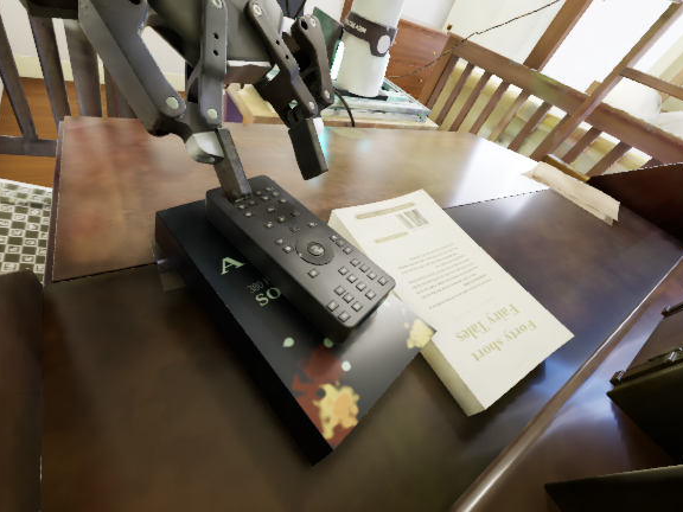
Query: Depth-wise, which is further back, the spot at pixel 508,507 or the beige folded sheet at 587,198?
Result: The beige folded sheet at 587,198 lies farther out.
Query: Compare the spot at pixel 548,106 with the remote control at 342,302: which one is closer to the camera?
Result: The remote control at 342,302 sits closer.
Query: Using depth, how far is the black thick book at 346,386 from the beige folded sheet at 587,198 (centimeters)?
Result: Looks like 70.2 cm.
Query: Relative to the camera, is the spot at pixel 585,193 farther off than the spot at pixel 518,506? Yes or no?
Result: yes
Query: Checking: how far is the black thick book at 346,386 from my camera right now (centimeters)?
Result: Maybe 15.9 cm.
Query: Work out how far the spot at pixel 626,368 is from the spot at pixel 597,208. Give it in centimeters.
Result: About 43.9 cm apart.
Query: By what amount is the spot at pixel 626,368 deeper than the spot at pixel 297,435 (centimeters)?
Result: It's 14.0 cm deeper.
